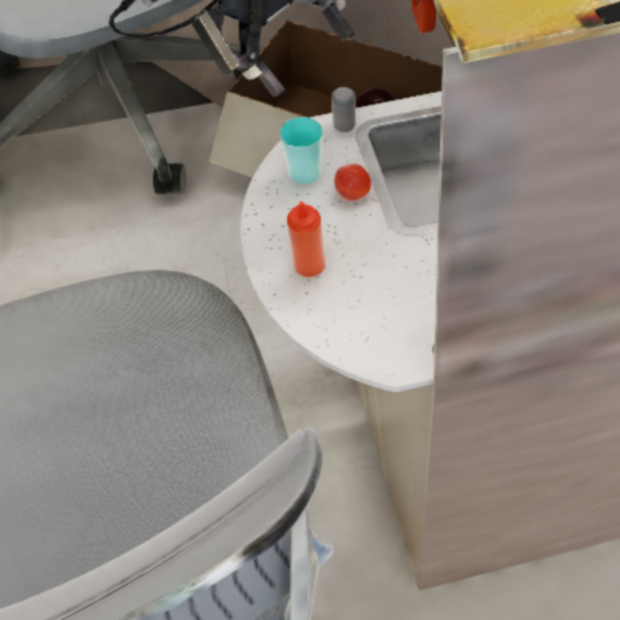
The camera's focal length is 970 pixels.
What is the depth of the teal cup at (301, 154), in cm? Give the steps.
True span ≈ 7.7 cm
Edge pixels: (301, 117), (301, 183)
Span in the image = 183 - 117 = 66 px
Depth = focal length × true span / span in the image = 970 × 7.7 / 66 = 113.2 cm
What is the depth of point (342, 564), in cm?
136.9
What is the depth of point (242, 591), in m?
0.81
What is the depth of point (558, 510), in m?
1.24
